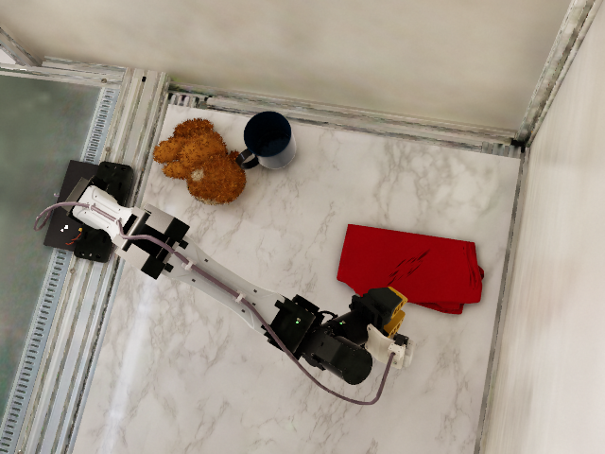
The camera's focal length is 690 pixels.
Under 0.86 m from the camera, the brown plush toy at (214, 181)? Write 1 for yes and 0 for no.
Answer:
0
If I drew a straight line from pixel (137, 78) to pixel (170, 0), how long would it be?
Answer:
0.34 m
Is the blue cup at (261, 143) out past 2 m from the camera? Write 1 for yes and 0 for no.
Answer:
0
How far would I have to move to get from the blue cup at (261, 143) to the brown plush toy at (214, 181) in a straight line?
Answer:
0.15 m
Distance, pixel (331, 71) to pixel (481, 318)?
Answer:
0.52 m
